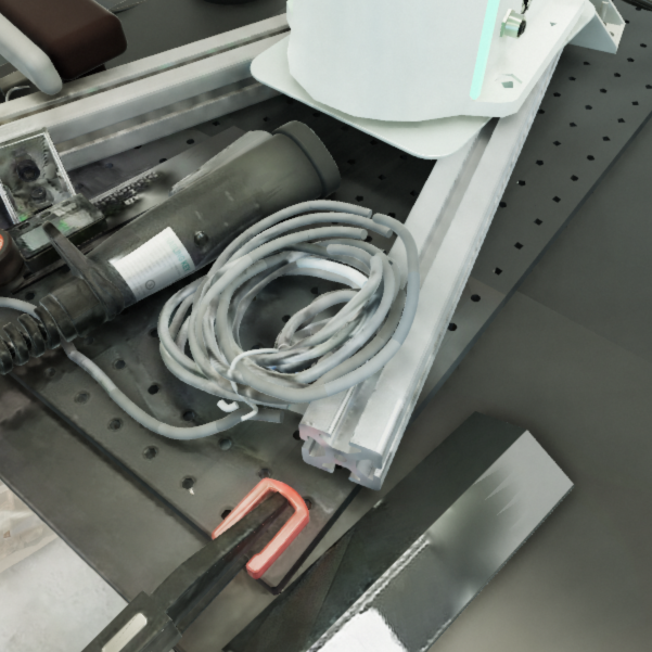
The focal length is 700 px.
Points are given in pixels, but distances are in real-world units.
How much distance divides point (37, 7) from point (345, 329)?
1.078 feet

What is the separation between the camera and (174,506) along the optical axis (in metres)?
0.329

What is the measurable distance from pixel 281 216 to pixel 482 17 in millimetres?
156

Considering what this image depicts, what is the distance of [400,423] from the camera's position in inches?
12.64

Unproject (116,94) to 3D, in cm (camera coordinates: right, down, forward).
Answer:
(-13.5, -14.9, 45.1)

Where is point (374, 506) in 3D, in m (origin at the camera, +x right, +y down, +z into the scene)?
(0.023, 0.085, 0.336)

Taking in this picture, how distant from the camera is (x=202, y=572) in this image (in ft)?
0.917

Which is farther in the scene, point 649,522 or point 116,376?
point 116,376

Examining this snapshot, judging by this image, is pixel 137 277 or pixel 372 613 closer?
pixel 372 613

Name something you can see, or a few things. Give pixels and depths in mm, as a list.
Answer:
- brown block (40, 41): 441 mm
- long dark rectangular slab (317, 641): 287 mm

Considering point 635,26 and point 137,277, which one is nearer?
point 137,277

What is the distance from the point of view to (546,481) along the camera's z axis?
1.093 feet

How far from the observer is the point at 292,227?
1.288 feet

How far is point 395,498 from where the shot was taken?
13.19 inches

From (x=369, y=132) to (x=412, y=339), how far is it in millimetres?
152

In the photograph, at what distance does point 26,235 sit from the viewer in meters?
0.410

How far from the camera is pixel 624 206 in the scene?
0.452 meters

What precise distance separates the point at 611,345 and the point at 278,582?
22.1cm
